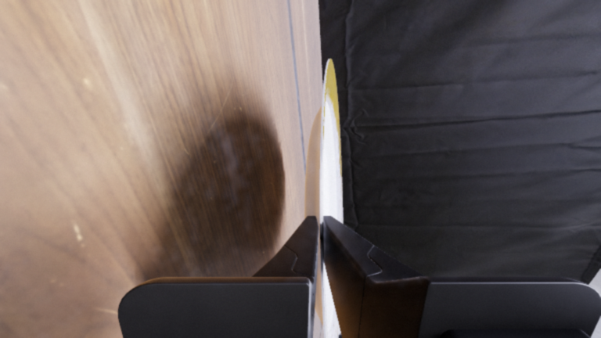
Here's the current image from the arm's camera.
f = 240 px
Taking depth into account, the spot at pixel (174, 274) and the spot at pixel (409, 34) are 69.8 centimetres apart.
Relative to the camera, the spot at pixel (174, 274) sits at a depth of 17.7 centimetres.
The straight-line distance between the spot at pixel (170, 49) and the spot at pixel (52, 307) is 16.1 centimetres.
The distance between the lens and the spot at pixel (170, 49) is 16.8 centimetres.
Of the spot at pixel (28, 78) and the spot at pixel (136, 274), the camera is farther from the spot at pixel (136, 274).
